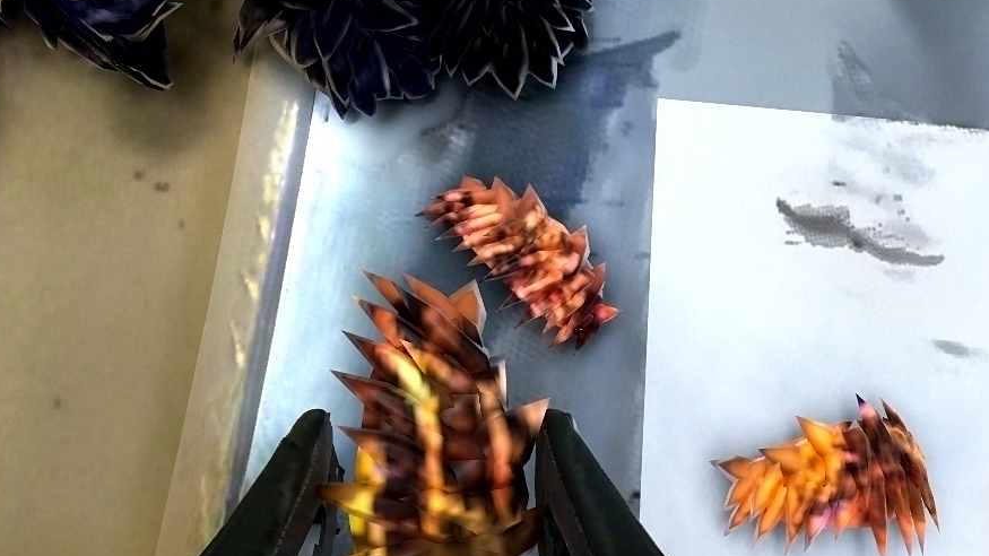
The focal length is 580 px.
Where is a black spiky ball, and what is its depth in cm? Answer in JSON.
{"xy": [315, 6], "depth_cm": 18.0}
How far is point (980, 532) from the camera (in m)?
0.19
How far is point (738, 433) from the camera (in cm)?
19.0
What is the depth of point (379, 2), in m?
0.18
